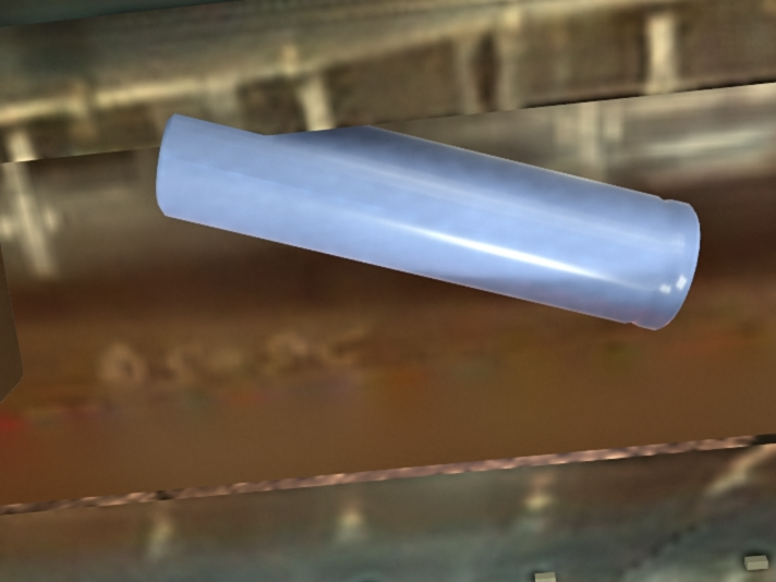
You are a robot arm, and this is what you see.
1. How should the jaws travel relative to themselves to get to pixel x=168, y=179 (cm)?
Left: 3.1 cm, up: 0.3 cm, forward: 3.3 cm.
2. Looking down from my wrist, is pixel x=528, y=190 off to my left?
No.
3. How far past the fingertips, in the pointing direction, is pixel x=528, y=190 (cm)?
3.7 cm.
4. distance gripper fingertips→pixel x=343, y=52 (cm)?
4.1 cm.
